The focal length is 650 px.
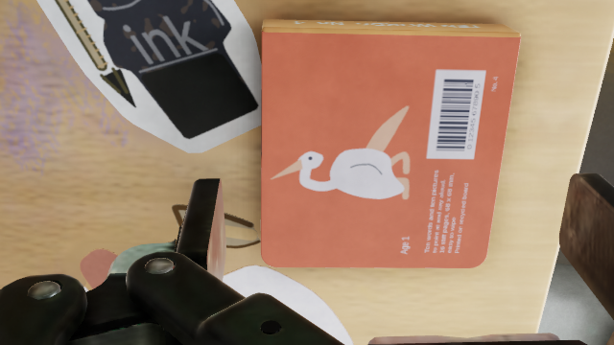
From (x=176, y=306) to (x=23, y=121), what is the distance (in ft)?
0.37

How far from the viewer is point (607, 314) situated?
911 millimetres

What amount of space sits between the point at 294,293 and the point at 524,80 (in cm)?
10.1

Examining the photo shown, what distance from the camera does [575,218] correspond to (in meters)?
0.16

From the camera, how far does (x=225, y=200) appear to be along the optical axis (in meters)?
0.20

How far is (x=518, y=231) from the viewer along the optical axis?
0.703ft

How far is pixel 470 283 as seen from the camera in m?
0.22

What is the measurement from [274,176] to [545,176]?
8.8cm

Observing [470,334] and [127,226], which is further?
[470,334]

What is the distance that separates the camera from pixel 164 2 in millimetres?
177

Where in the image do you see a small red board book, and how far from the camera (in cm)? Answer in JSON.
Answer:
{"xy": [379, 195], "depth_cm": 18.7}

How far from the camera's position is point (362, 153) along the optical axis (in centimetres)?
18.2

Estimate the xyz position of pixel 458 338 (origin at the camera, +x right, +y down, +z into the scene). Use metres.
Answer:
(0.024, 0.026, 0.101)

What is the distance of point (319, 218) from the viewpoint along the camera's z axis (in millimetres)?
190

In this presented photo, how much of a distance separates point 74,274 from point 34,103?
0.196 feet

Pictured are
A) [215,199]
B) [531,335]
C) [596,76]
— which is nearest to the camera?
[531,335]

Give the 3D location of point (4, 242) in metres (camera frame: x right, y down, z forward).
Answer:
(-0.097, 0.023, 0.207)

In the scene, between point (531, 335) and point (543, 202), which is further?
point (543, 202)
